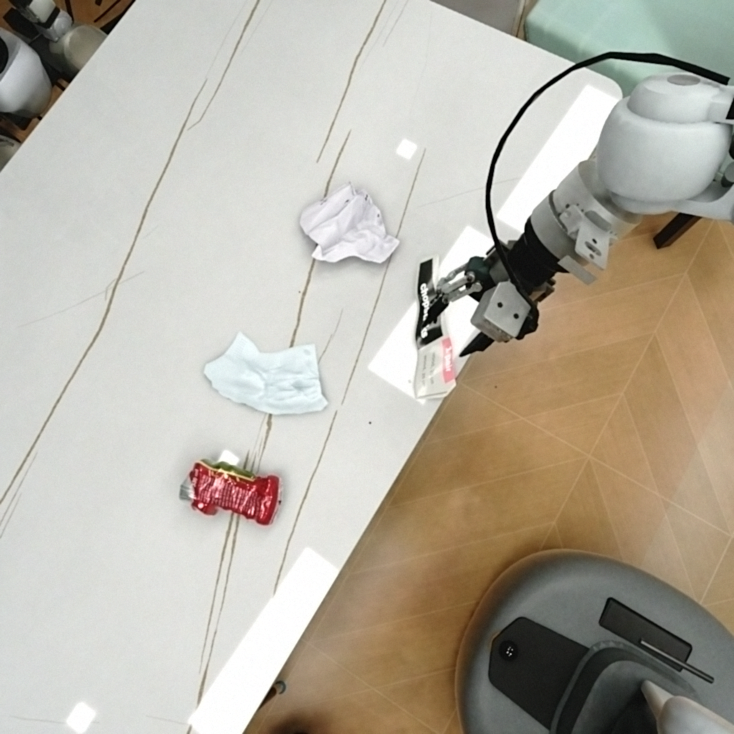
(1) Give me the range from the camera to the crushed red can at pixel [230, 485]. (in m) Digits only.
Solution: 0.666
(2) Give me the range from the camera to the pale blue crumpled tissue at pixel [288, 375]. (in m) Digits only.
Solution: 0.717
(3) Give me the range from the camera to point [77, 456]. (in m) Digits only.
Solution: 0.735
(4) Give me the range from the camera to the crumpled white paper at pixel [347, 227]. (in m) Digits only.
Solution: 0.748
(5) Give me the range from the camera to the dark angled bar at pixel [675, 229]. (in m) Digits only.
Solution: 1.406
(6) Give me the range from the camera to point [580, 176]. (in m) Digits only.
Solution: 0.451
